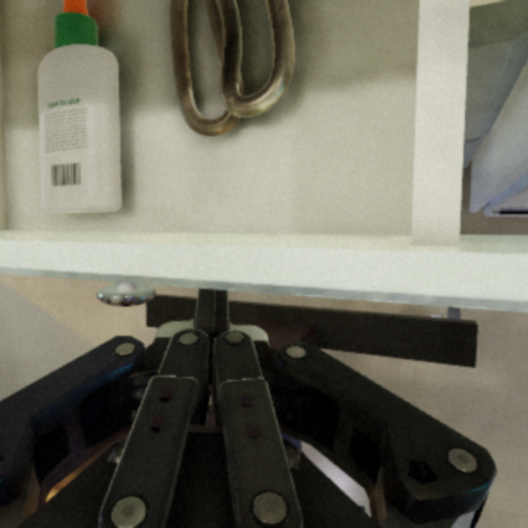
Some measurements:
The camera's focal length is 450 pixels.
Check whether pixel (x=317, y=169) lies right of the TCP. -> Yes
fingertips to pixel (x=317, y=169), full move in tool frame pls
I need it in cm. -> 5.3 centimeters to the right, 3.3 centimeters up, 7.5 centimeters forward
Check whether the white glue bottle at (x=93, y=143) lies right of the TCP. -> No
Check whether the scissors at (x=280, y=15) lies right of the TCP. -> Yes
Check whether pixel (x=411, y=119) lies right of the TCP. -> Yes
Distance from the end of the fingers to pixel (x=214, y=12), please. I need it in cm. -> 16.0 centimeters
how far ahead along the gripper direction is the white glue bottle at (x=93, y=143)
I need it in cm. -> 11.4 centimeters
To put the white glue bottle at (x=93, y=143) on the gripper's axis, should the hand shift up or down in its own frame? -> Up
